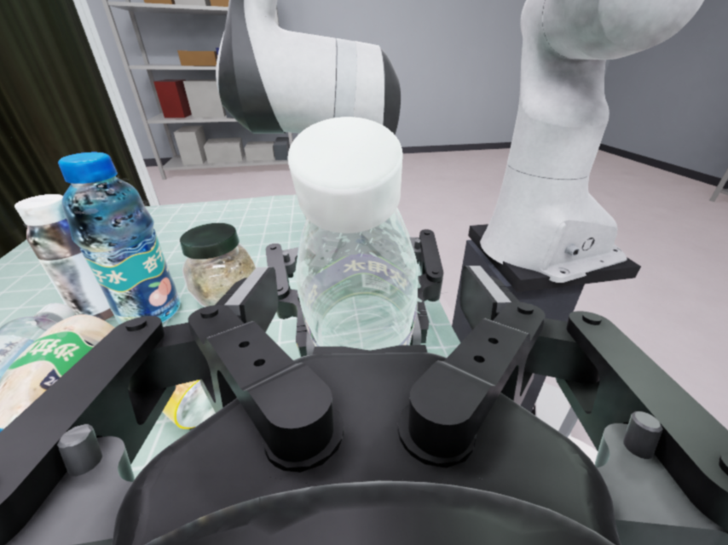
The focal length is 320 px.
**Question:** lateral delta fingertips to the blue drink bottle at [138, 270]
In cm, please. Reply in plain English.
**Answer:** 25 centimetres left or so.

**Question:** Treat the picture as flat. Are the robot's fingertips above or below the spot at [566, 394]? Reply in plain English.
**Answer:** The robot's fingertips appear above the spot at [566, 394] in the picture.

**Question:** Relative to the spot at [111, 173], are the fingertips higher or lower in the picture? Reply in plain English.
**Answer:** In the picture, the fingertips appear lower than the spot at [111, 173].

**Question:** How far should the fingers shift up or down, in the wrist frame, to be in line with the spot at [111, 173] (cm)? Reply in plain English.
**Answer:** Target offset 3 centimetres up.

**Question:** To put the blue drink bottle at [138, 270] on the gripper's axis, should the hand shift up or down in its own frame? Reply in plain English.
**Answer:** Go down.

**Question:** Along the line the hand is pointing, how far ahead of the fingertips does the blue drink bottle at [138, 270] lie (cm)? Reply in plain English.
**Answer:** 19 centimetres or so.

